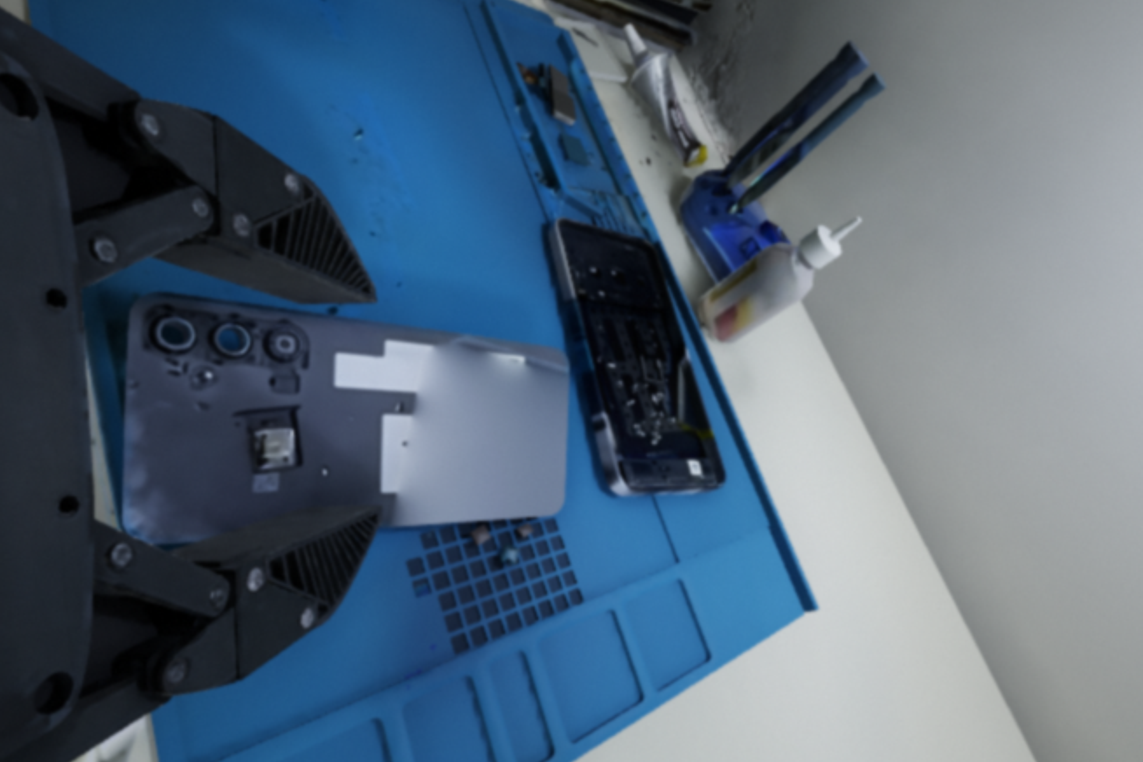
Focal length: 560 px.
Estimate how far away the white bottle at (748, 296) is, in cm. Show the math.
True size ≈ 7.1 cm
Edges: (704, 326), (805, 258)
Size in the image = √((805 − 704)² + (326 − 258)²) = 122 px
Depth = focal length × true size / size in the image = 560 × 7.1 / 122 = 32.6 cm
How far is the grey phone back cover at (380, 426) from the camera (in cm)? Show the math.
True size ≈ 14.9 cm
Edges: (124, 417), (565, 433)
Size in the image = √((565 − 124)² + (433 − 417)²) = 441 px
Depth = focal length × true size / size in the image = 560 × 14.9 / 441 = 18.9 cm
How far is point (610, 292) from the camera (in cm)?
31.6
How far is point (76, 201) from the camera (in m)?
0.092
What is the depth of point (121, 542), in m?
0.087
